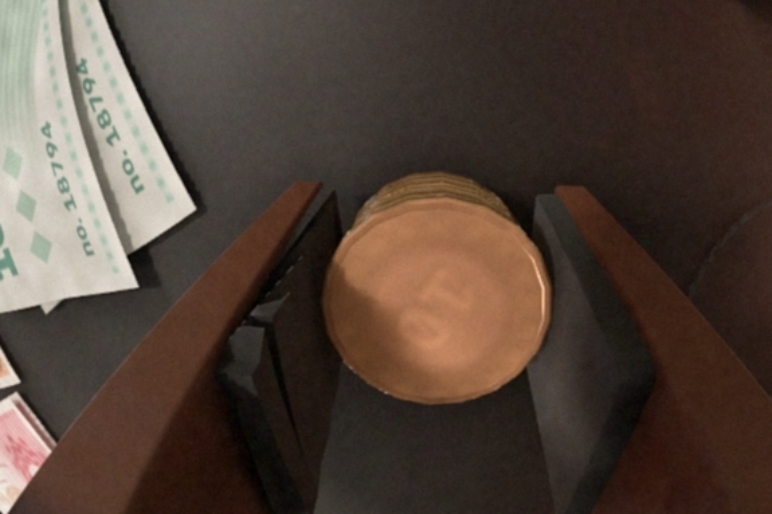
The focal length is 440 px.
Question: My fingers vs the green note @ 2,24: how far apart, left to right?
(1) right by 4 inches
(2) left by 4 inches
Answer: (2) left by 4 inches

Question: which way in the cam pic up or down so the jaws face the green note @ 2,24
(1) down
(2) up
Answer: (2) up

